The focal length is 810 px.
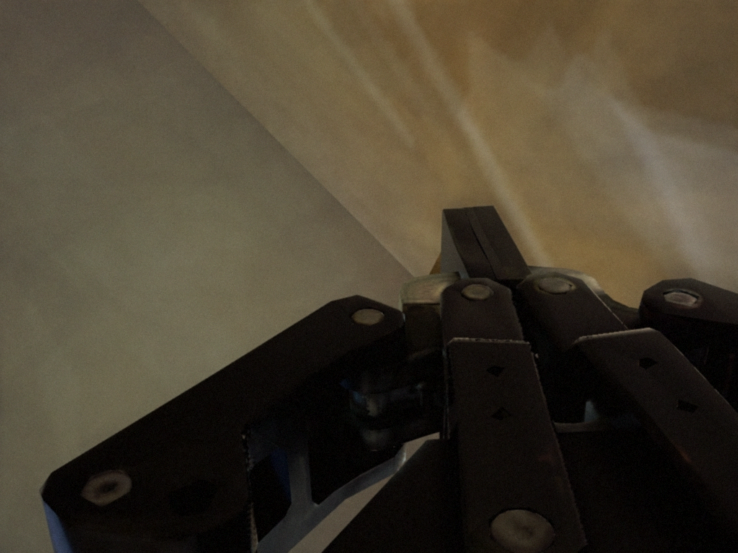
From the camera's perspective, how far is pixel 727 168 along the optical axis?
0.137 meters

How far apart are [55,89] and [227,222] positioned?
0.068 metres

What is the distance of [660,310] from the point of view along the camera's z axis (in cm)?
12.2

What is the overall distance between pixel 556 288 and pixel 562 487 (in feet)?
0.169

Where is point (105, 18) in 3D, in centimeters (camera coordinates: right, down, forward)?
(-8.5, -8.4, 26.1)

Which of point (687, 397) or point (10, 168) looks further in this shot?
point (10, 168)

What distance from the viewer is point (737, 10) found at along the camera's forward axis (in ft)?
0.386

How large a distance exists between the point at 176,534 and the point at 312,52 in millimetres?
151

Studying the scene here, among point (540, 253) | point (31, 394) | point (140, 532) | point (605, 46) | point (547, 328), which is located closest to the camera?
point (140, 532)

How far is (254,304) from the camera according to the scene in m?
0.237

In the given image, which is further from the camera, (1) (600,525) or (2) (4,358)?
(2) (4,358)

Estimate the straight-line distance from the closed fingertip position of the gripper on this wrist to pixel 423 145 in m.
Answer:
0.037

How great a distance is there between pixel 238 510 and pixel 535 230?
0.121 meters

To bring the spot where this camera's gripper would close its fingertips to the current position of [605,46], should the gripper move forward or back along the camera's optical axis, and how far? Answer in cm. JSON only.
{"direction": "back", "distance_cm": 3.5}

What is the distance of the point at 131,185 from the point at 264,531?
0.157 metres

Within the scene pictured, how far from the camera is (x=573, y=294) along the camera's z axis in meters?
0.126

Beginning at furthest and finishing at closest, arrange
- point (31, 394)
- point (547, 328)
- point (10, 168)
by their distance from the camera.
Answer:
point (10, 168) → point (31, 394) → point (547, 328)

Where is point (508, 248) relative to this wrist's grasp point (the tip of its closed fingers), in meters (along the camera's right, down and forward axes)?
(0.005, 0.000, -0.026)

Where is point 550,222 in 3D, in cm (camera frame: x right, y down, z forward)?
(4.1, -1.2, 18.2)

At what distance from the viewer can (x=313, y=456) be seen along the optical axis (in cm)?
12.4

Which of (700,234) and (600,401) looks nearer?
(600,401)

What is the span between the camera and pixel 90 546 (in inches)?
3.33

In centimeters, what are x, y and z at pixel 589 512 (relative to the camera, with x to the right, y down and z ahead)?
(2.4, 2.5, 8.7)

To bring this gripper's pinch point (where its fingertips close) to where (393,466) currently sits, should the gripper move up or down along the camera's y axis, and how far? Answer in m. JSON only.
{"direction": "down", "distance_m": 0.036}

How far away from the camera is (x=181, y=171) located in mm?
247

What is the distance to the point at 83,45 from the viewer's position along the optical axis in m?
0.256

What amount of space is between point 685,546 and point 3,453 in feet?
0.594
